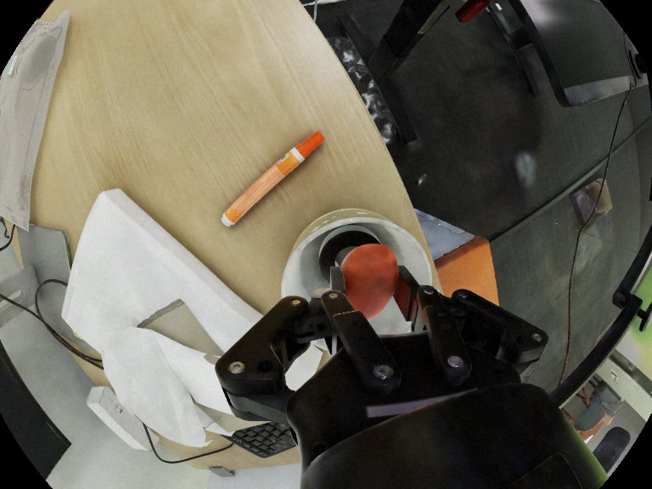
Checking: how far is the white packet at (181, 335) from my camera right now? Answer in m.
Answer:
0.250
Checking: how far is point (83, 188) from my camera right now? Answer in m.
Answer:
0.233
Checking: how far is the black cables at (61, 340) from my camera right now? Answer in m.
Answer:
0.280
